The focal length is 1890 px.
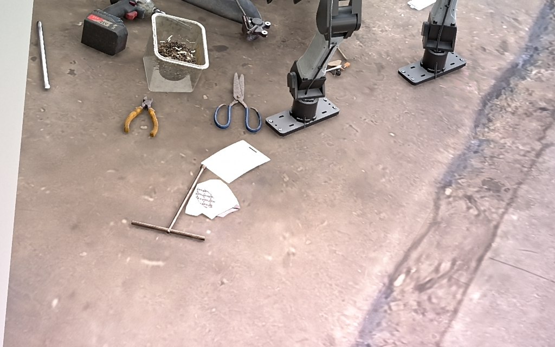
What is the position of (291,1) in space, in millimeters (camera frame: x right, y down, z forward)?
(39, -471, 5200)

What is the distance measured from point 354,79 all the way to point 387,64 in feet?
0.416

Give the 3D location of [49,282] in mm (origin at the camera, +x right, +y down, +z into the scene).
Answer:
(-506, 241, 4195)

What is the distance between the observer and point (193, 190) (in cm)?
451.5

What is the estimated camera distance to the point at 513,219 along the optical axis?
4.651 meters

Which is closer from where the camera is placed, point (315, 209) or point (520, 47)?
point (315, 209)

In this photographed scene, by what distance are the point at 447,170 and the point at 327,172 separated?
33.8 centimetres

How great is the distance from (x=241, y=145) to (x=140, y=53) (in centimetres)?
43.0

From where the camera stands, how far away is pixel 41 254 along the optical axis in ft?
13.978

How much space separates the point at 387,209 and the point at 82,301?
84.9 centimetres

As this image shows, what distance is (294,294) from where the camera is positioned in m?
4.301

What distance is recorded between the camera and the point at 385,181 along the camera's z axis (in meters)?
4.677

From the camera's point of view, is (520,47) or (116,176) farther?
(520,47)

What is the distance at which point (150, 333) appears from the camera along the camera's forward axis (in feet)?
13.515

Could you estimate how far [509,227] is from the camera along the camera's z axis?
462.5cm

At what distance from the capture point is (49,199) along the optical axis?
4.410 metres
